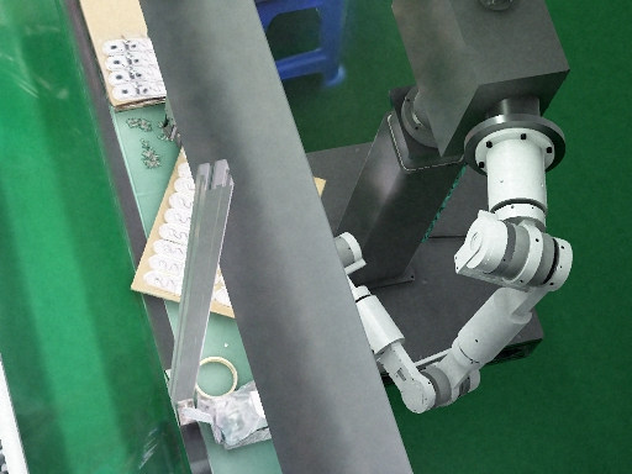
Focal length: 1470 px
Question: the white oval capsule near (169, 248) further than 1.3 metres from cam
Answer: Yes.

Question: the oval electronic module near (115, 63) further than 1 metre from cam
Answer: Yes.

Question: point (312, 314) further than 1 metre from cam
Answer: Yes.

